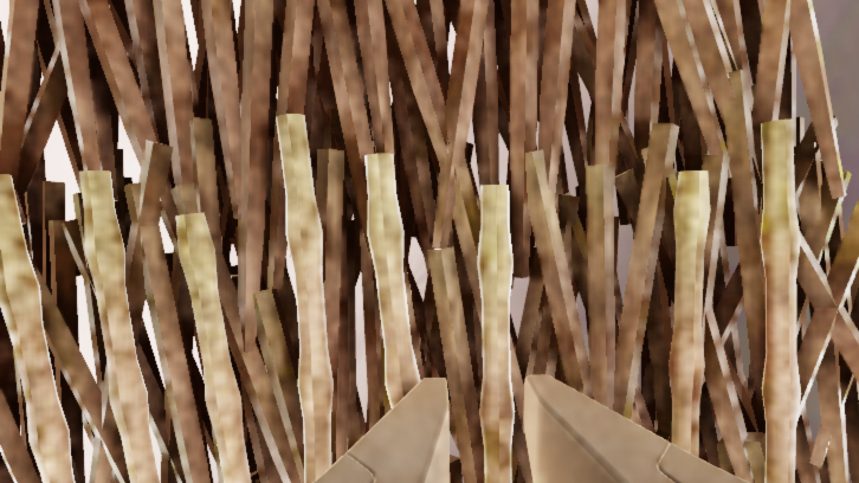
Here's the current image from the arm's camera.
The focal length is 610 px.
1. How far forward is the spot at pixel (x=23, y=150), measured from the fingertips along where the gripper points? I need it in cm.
3.0 cm
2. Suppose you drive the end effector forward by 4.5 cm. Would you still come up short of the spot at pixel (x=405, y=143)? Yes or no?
No
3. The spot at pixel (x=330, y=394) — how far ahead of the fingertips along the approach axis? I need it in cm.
0.7 cm
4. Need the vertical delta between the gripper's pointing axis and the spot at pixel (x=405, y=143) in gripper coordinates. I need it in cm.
4.4 cm up
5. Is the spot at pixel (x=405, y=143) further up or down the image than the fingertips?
Up
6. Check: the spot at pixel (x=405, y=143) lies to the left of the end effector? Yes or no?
Yes
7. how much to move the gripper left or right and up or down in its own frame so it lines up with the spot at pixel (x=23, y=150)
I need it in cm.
9.0 cm left / 4.2 cm up
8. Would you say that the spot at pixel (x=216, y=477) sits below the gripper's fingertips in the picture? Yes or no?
Yes
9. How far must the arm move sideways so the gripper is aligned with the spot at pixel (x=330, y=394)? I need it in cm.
2.9 cm left
